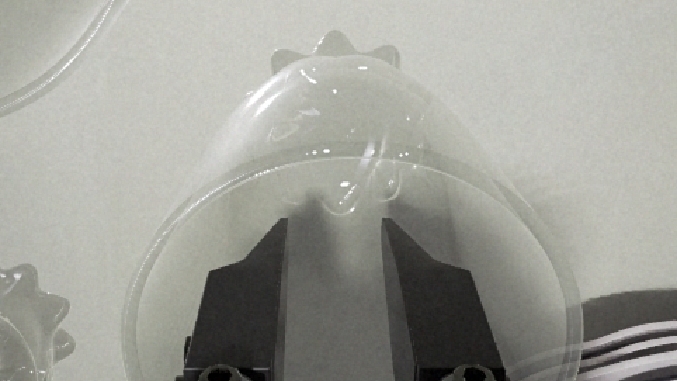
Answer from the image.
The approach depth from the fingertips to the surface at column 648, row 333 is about 2.3 centimetres.
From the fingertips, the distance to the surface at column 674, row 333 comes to 10.8 centimetres.
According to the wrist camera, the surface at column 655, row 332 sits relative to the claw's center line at 4.7 centimetres down.
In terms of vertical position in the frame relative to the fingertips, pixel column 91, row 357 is further down.
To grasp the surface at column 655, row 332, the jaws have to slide right.
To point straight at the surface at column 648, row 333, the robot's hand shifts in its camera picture down.
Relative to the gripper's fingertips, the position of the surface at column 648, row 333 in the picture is lower.
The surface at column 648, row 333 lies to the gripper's right.
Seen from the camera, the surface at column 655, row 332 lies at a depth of 19.9 centimetres.
